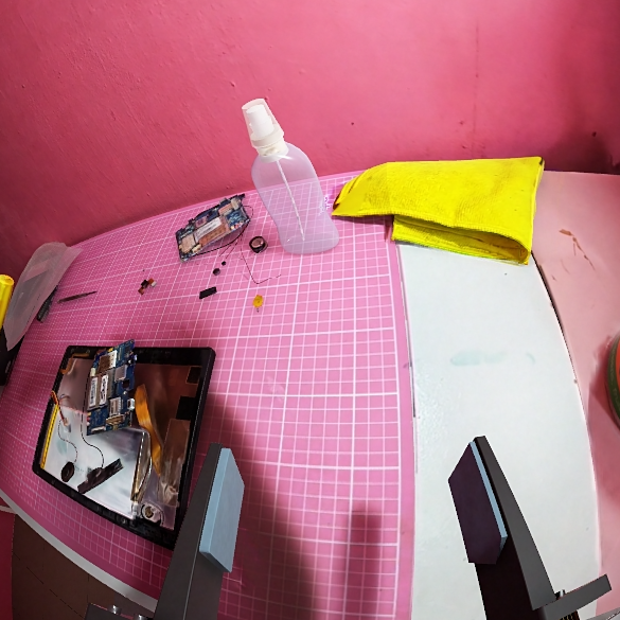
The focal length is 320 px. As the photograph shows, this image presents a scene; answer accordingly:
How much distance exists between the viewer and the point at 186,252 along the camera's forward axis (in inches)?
13.78

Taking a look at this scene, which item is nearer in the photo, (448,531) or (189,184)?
(448,531)

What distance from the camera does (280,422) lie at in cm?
21.9

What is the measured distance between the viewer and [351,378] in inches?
8.74

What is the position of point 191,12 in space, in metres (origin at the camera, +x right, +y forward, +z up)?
(-0.120, 0.204, 0.289)

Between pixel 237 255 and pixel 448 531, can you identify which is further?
pixel 237 255

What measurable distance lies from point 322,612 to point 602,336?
0.278 metres

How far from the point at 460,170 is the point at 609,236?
17.1 centimetres

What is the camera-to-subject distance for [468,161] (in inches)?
11.32

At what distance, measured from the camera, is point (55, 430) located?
0.862ft

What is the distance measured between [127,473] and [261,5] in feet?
1.420

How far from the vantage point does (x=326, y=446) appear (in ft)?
0.659

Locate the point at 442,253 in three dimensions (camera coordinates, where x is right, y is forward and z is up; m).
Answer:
(0.113, 0.257, 0.048)

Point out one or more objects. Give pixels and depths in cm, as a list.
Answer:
- tablet battery (127, 439): 23.4 cm
- translucent spray bottle (305, 232): 27.1 cm
- yellow cloth (446, 197): 25.4 cm
- open tablet (170, 438): 22.9 cm
- blue circuit board (230, 215): 36.2 cm
- translucent plastic bag (56, 258): 43.8 cm

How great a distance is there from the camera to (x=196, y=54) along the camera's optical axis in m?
0.246

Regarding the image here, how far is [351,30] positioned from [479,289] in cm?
26.6

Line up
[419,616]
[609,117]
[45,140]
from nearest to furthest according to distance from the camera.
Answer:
[419,616] < [609,117] < [45,140]

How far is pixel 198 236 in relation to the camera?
1.167ft
